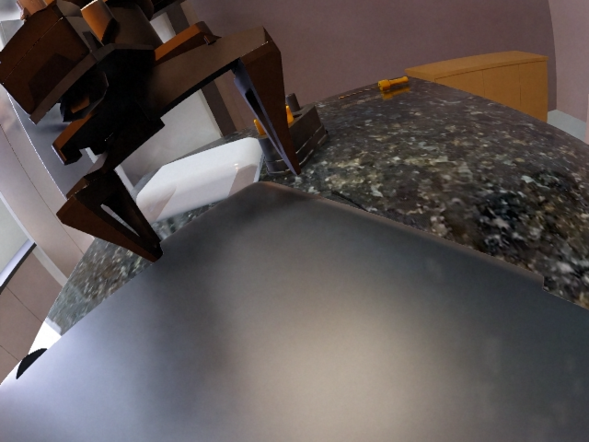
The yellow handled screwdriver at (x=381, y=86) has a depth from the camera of 41.6cm.
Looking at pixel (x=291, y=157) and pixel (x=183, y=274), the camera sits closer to pixel (x=183, y=274).
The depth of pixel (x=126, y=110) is 13.7cm.
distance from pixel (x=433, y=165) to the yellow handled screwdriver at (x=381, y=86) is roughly 28.9cm
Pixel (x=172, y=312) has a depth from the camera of 9.7cm.
